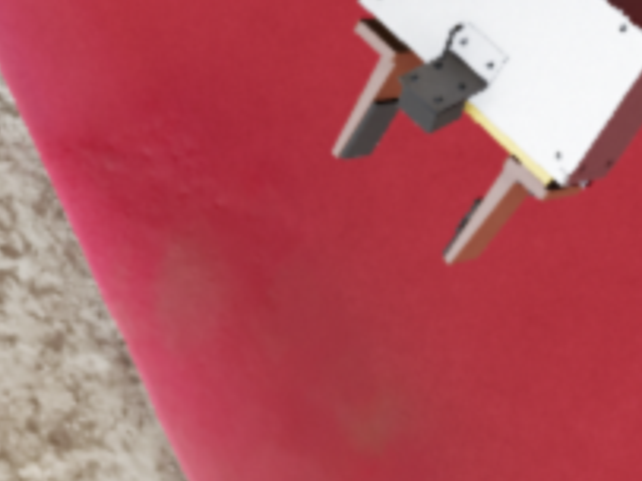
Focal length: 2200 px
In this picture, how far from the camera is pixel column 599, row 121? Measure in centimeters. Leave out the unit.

100

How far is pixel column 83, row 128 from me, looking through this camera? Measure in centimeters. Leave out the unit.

152

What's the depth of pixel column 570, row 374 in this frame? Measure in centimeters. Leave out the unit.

140

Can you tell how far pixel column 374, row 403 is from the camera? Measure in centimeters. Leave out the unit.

141

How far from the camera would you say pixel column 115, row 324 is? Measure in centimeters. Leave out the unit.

146

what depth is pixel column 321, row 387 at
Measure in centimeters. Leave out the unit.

142

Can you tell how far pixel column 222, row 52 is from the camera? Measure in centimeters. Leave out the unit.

153

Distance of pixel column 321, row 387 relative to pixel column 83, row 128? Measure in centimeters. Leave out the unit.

26

